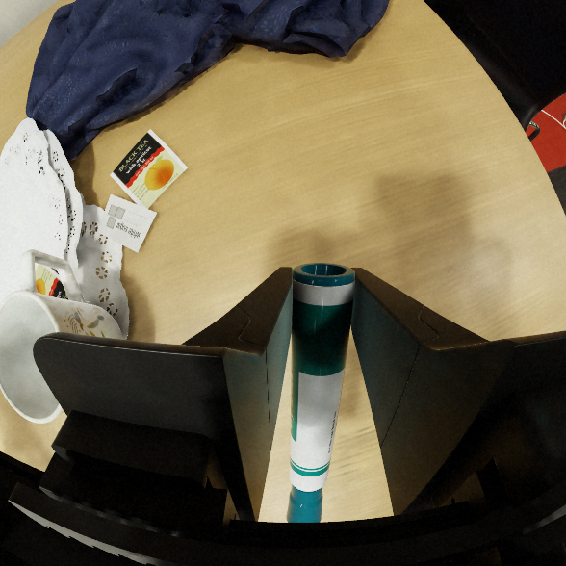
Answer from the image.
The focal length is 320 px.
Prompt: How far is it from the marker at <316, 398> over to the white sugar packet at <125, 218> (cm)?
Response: Approx. 23.3 centimeters.

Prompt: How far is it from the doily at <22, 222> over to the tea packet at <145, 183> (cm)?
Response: Approx. 16.9 centimeters.

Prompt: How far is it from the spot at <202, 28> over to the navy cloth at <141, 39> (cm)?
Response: Approx. 6.3 centimeters.

